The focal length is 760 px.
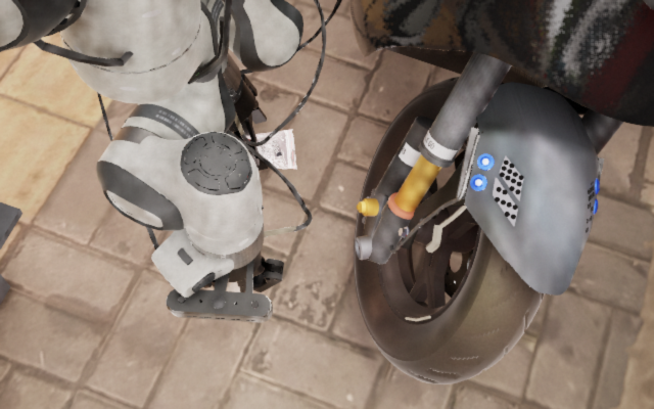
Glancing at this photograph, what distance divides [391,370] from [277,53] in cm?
49.1

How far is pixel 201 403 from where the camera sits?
1087 mm

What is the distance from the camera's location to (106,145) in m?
1.28

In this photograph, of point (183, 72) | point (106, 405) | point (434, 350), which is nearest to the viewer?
point (183, 72)

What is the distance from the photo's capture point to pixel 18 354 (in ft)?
3.62

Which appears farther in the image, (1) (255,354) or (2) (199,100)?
(1) (255,354)

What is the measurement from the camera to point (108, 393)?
1.08m

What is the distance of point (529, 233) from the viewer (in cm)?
80.4

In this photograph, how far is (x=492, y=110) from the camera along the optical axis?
0.84m

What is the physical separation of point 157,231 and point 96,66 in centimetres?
65.9

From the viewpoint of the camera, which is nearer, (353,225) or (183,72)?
(183,72)

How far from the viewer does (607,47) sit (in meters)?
0.72

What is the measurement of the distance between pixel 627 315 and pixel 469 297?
45.6 centimetres

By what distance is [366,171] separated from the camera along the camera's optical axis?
1.29 metres

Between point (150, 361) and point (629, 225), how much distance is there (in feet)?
2.63

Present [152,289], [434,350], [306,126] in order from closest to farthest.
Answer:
[434,350], [152,289], [306,126]

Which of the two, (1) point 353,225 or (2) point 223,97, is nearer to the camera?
(2) point 223,97

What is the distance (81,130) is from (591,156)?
2.734ft

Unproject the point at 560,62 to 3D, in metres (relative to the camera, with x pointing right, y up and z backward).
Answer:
(0.226, 0.137, -0.738)

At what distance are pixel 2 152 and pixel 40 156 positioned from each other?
0.06 metres

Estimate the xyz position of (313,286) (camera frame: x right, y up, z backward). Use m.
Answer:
(-0.021, -0.128, -1.181)

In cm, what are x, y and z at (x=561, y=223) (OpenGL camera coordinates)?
(25.2, -2.0, -81.6)

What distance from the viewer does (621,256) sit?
124.0 centimetres
